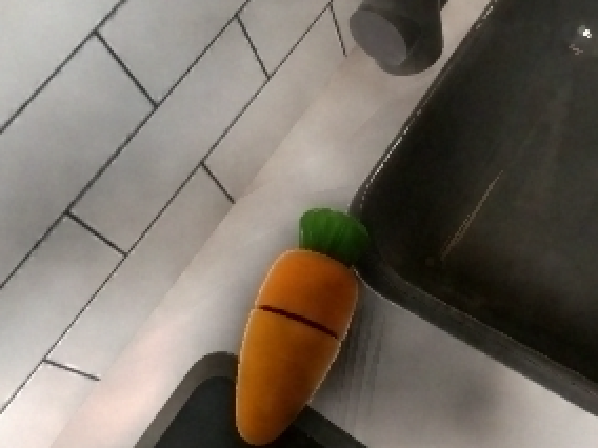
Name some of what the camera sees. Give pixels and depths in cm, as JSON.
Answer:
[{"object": "carrot", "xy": [285, 350], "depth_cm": 19.8}]

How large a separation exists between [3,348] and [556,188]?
262 millimetres

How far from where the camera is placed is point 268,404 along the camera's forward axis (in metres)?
0.20

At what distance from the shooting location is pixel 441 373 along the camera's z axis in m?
0.21

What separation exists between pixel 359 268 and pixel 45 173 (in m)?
0.12

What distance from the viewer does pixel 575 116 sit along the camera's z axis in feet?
1.00

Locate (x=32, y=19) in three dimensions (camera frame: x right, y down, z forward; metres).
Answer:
(-0.073, -0.057, 0.168)

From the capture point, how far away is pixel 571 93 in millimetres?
312

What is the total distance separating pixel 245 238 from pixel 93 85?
0.328ft

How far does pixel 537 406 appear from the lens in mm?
195

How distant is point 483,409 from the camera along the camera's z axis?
0.20 meters

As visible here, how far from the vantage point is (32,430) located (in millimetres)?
236

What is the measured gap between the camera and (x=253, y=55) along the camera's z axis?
9.58 inches

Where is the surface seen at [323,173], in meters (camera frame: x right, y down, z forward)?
(0.014, -0.023, 0.269)
